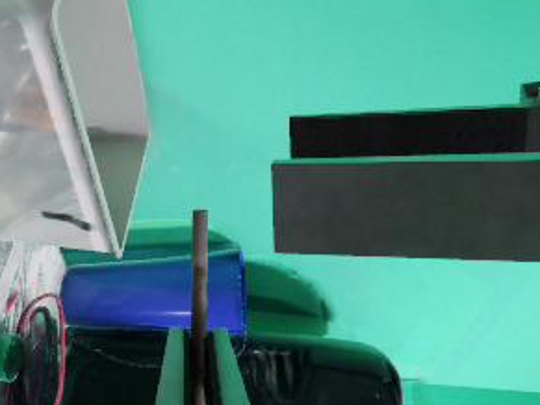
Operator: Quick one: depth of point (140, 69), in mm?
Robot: The camera is 358 millimeters from point (140, 69).
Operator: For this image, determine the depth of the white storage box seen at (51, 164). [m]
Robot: Estimated at 0.275 meters.
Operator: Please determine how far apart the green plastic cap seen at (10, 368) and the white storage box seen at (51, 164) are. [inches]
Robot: 6.8 inches
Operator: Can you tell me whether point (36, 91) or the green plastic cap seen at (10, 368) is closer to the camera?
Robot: Point (36, 91).
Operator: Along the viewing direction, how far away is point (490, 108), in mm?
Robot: Around 199 millimeters.
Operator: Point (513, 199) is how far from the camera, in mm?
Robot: Close to 128 millimeters.
